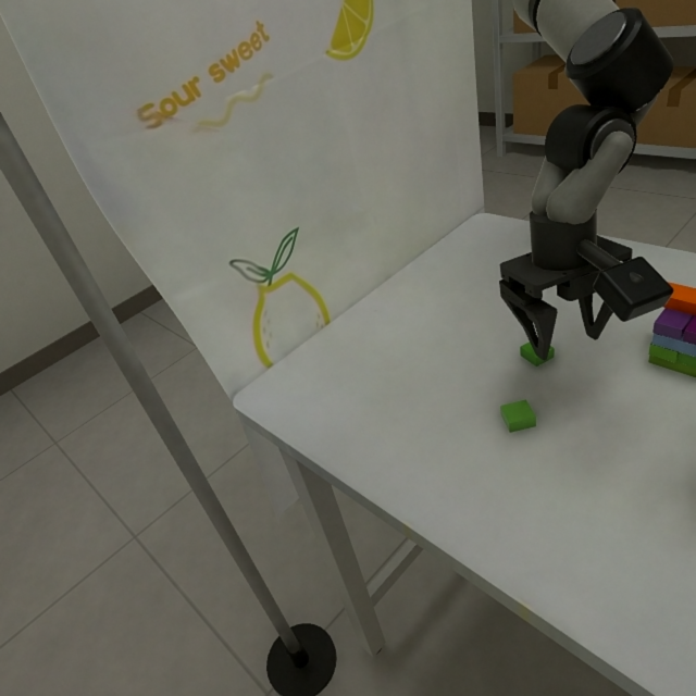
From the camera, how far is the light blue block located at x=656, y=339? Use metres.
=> Close to 0.603 m.
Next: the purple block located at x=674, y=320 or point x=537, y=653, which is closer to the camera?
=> I'd say the purple block located at x=674, y=320.
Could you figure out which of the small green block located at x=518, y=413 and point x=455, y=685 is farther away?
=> Point x=455, y=685 sits farther back.
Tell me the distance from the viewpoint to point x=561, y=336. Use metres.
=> The depth is 0.696 m.
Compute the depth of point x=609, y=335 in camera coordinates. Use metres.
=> Depth: 0.680 m.
